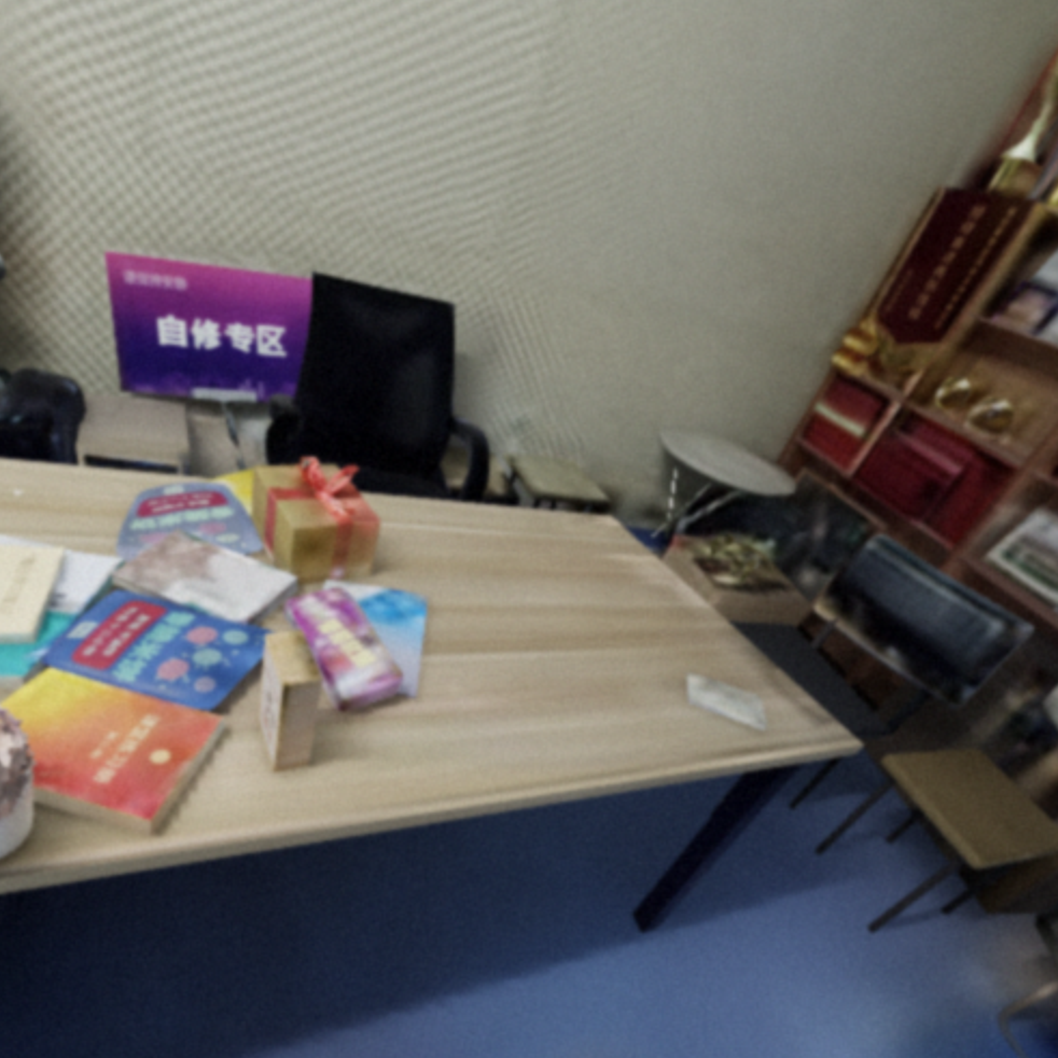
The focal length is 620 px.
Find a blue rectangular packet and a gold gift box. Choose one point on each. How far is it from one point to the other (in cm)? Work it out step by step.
Blue rectangular packet: pixel (182, 664), depth: about 81.9 cm
Gold gift box: pixel (313, 544), depth: about 103.2 cm
Gap across the image: about 20.8 cm
Depth gap = 103.2 - 81.9 = 21.3 cm
Total distance = sqrt(gap across the image^2 + depth gap^2) = sqrt(20.8^2 + 21.3^2) = 29.8 cm
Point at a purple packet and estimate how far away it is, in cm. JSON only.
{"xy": [337, 656], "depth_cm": 89.6}
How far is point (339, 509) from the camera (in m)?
1.058
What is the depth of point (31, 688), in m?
0.730
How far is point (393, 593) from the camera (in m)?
1.115
